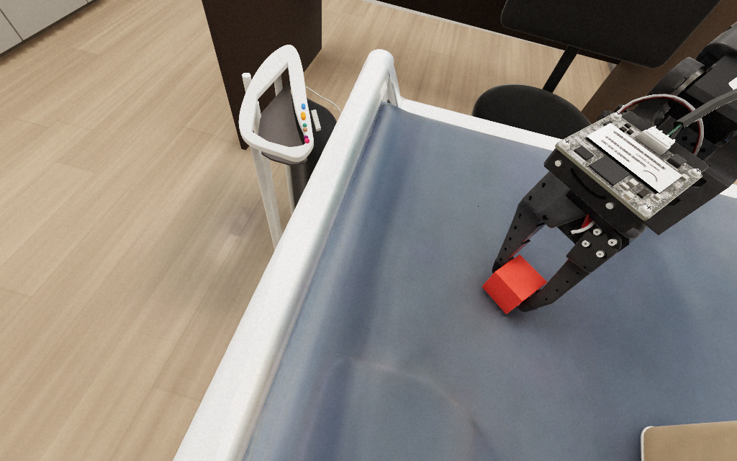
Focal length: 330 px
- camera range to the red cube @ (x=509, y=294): 10.3 in
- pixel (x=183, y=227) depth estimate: 43.5 in
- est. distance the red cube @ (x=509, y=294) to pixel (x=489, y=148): 7.9 in
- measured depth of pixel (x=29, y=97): 53.0 in
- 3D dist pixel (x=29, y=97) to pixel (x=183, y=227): 37.5 in
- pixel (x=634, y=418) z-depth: 9.7 in
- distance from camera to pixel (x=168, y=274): 39.9 in
